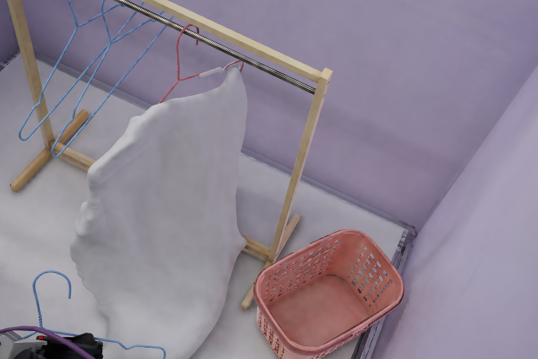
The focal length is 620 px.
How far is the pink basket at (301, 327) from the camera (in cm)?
129.5
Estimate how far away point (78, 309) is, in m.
1.30
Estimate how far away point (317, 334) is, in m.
1.36
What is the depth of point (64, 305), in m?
1.30
